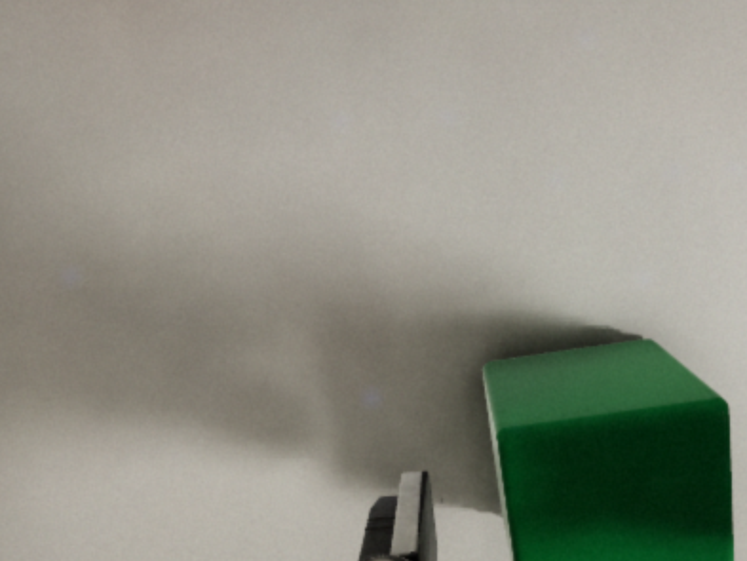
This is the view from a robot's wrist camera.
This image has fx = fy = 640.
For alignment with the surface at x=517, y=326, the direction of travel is left.
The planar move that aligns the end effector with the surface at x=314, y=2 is 71mm left and 116mm up.
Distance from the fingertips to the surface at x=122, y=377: 133mm.
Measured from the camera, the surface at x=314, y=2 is 156mm away.
